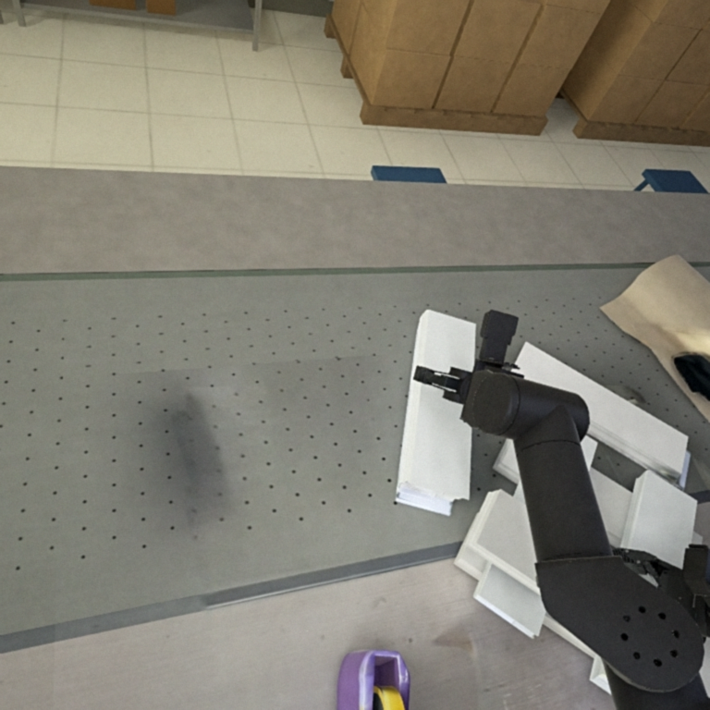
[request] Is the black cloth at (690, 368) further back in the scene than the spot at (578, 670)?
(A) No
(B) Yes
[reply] B
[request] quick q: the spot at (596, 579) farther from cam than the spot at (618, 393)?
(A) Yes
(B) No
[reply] B
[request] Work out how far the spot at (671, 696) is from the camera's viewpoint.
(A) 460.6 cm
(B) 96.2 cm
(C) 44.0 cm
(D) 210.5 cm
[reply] C
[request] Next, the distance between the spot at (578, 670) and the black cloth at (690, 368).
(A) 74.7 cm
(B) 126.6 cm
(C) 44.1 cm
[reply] A
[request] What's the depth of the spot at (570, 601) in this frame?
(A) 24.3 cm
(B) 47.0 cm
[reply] B
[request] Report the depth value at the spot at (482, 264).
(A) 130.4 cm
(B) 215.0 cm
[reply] A
